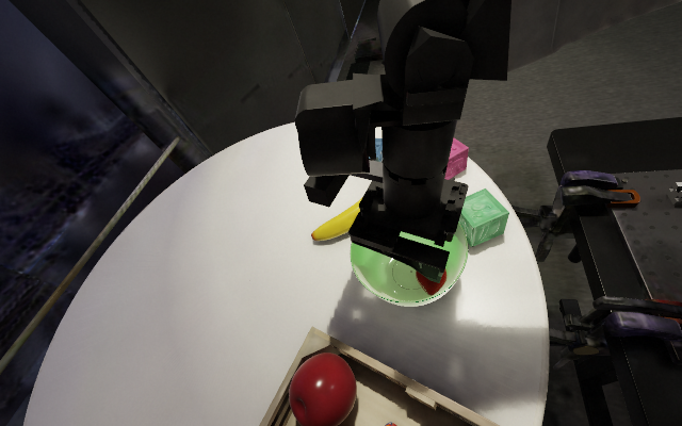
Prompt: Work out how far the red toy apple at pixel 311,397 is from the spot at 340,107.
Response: Around 29.0 cm.

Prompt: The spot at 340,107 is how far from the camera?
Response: Around 19.4 cm.

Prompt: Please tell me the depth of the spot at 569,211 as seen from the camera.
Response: Around 50.0 cm.

